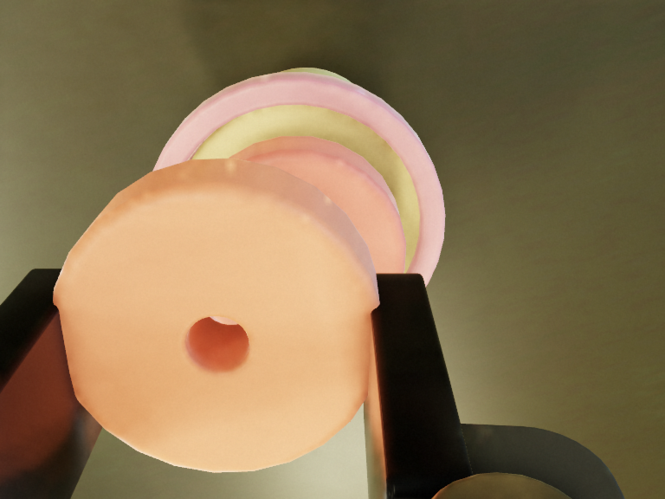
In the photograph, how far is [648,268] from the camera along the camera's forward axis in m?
0.197

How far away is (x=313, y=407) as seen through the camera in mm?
83

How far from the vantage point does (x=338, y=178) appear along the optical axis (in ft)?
0.377

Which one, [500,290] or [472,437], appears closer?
[472,437]

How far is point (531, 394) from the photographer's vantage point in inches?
8.39

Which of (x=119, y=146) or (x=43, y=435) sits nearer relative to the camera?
(x=43, y=435)

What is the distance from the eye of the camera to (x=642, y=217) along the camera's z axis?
191 millimetres

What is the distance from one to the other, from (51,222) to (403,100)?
0.312ft

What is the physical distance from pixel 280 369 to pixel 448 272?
12.1 cm

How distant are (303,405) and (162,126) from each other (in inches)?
4.44

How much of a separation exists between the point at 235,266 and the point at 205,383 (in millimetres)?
15

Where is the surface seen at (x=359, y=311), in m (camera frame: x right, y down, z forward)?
(0.003, 0.007, 0.078)

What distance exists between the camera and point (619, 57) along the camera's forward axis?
173 mm

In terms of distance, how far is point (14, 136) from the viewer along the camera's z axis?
0.178 meters

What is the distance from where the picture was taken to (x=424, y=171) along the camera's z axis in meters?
0.126

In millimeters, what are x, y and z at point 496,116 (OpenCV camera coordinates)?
(40, -33, 178)
